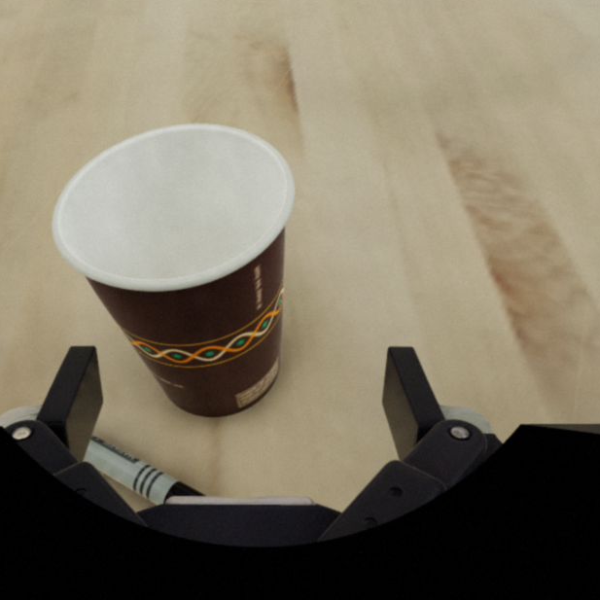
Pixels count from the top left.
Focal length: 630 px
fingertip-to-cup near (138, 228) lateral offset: left by 4.7 cm
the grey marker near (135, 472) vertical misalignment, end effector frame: down by 7.8 cm
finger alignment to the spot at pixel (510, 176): right by 15.7 cm, up by 0.2 cm
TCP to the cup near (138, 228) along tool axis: 9.0 cm
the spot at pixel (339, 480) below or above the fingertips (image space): below
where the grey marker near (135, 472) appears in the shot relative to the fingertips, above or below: below
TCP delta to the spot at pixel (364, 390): right by 5.5 cm, down by 6.3 cm, forward by 6.7 cm
